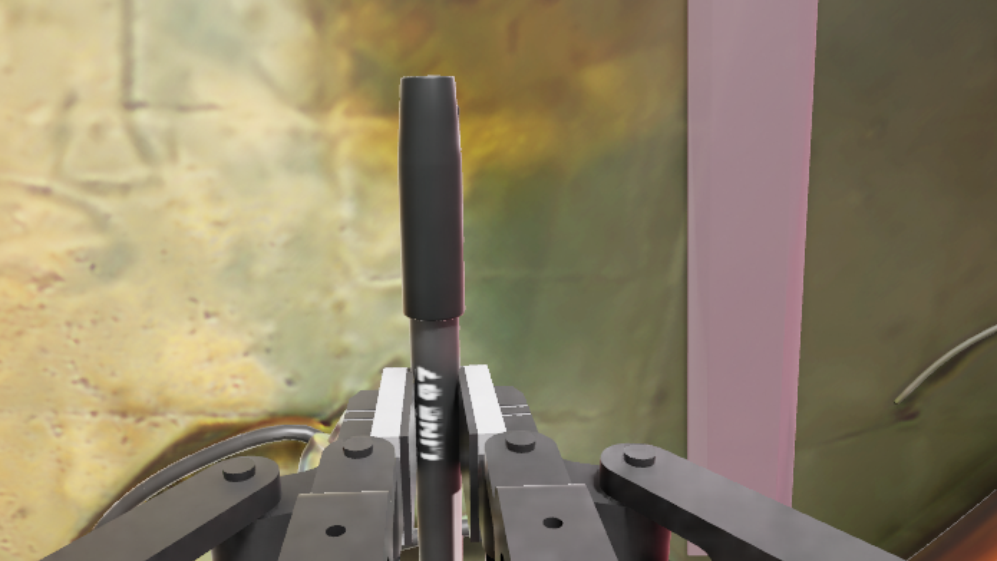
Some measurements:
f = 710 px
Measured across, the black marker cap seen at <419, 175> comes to 13 millimetres.
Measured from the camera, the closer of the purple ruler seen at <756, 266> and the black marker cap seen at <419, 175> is the black marker cap.
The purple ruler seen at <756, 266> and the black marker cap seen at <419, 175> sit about 123 millimetres from each other.
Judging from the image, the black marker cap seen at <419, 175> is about 47 millimetres long.
